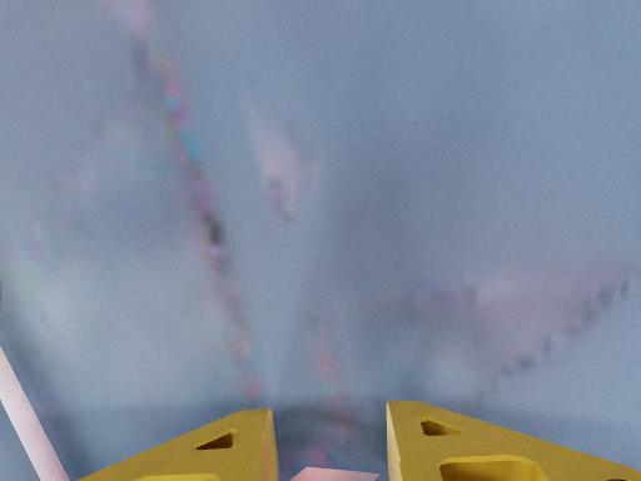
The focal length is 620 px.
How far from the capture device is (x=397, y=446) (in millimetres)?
74

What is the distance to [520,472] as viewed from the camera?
70mm

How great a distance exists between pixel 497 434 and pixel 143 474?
4.3 centimetres

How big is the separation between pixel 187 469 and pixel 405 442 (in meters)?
0.03

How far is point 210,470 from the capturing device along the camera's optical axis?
0.233 feet

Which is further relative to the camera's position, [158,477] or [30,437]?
[30,437]

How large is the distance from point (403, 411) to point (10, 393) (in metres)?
0.06

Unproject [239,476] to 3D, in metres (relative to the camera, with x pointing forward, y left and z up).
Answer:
(0.069, 0.009, -0.026)

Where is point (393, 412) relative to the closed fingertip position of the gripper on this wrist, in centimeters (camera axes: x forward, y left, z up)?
(-0.9, -0.8, 0.4)

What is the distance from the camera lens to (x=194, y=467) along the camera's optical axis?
0.07 m

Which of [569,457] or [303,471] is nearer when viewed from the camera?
[569,457]

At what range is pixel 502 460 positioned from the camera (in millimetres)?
70

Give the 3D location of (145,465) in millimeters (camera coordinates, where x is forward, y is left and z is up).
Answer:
(73, 21, -27)

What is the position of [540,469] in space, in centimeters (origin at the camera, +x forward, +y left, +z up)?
(6.7, -2.4, -2.5)

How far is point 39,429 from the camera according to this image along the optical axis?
91mm

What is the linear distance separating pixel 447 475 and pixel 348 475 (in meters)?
0.03

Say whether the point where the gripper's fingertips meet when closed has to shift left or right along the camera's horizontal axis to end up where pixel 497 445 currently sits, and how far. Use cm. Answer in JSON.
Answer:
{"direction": "right", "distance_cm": 1.9}

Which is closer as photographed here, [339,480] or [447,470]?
[447,470]

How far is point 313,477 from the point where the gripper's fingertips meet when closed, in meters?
0.008

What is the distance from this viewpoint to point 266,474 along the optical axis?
8.0cm

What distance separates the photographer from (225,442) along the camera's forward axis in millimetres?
82

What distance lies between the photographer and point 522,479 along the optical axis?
0.229 ft
